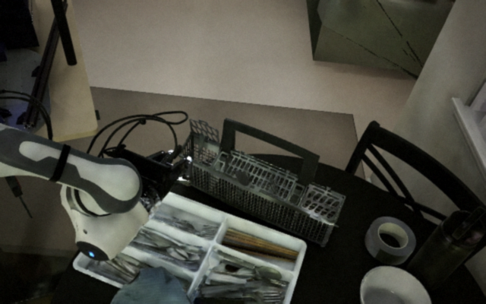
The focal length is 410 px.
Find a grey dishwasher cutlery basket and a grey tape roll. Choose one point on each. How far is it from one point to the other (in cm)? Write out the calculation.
Grey dishwasher cutlery basket: at (217, 147), depth ≈ 112.3 cm
Grey tape roll: at (386, 256), depth ≈ 104.6 cm
Offset across the image ≈ 52.2 cm
Depth offset = 112.3 - 104.6 = 7.7 cm
Total distance = √(offset across the image² + depth offset²) = √(52.2² + 7.7²) = 52.8 cm
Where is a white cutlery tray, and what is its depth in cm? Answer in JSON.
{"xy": [207, 215], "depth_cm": 110.6}
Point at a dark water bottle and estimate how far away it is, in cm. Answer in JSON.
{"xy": [461, 227], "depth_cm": 85.3}
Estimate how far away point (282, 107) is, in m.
2.625
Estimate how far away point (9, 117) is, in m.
1.093
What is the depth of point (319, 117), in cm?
258.9
